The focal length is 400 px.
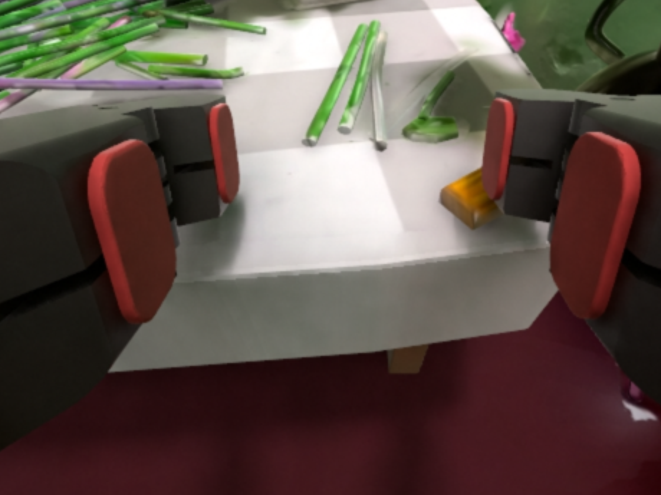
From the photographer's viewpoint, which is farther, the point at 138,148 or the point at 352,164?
the point at 352,164

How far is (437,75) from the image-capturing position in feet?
0.820

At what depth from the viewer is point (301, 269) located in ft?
0.538

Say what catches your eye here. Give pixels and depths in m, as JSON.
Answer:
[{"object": "purple rod", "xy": [124, 85], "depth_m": 0.233}, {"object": "green rod", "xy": [150, 29], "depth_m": 0.267}, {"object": "thin rod", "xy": [84, 66], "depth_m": 0.255}]

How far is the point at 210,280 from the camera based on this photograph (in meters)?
0.165

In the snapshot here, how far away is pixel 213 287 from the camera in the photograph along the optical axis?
0.169 metres

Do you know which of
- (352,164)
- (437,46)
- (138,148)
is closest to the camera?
(138,148)

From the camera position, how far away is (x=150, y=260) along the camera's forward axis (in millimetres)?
83

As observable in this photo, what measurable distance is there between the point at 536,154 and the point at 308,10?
0.267m

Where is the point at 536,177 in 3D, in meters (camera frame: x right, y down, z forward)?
(0.066, -0.023, 0.123)

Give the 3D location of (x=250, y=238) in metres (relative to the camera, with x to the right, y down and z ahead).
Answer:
(-0.034, -0.004, 0.174)

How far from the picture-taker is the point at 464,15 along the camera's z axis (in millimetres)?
303

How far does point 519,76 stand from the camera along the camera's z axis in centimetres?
24.6

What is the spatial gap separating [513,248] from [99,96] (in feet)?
0.829

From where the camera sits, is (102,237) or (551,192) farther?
(551,192)

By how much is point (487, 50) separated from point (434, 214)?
0.163m

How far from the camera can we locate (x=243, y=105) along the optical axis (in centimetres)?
23.6

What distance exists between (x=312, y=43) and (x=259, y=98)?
2.97 inches
